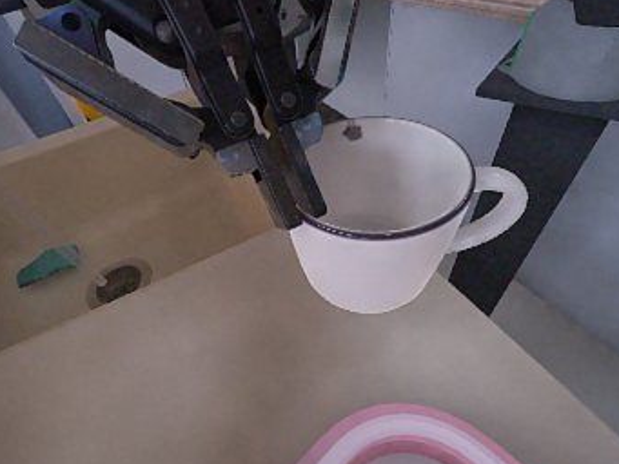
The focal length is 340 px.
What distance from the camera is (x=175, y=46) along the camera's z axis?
11.1cm

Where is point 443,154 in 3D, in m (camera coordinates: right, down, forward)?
(0.060, -0.035, 0.159)

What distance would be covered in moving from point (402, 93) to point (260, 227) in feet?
2.914

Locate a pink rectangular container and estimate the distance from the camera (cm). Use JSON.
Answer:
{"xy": [434, 426], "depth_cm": 14.7}

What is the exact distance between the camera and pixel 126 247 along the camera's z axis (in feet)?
1.756

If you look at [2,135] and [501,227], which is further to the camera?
[2,135]

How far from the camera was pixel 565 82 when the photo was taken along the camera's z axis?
430 mm

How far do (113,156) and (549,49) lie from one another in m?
0.628

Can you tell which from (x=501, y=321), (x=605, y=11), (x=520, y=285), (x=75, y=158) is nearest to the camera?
(x=605, y=11)

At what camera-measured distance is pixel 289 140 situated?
12.4 centimetres

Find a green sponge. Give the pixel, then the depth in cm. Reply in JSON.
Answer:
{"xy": [51, 263], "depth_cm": 49.7}

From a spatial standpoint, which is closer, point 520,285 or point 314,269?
point 314,269

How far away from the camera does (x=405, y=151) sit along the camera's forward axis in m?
0.177

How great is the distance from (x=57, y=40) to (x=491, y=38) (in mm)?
987

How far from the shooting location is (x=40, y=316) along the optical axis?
45.2 cm

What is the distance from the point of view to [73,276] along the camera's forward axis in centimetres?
50.1

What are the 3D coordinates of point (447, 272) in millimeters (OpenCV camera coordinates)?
(448, 134, 1168)

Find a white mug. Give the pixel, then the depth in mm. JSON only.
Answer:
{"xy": [365, 249], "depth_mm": 125}

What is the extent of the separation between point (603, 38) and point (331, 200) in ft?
1.333

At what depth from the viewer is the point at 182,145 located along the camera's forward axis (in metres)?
0.111
